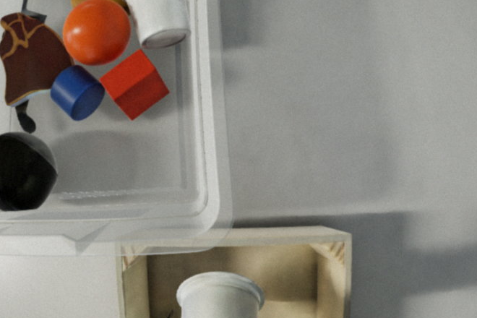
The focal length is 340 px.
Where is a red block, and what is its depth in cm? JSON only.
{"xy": [136, 90], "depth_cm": 21.8}
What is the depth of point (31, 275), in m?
0.237
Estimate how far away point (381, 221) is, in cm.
24.1
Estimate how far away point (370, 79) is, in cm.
25.2
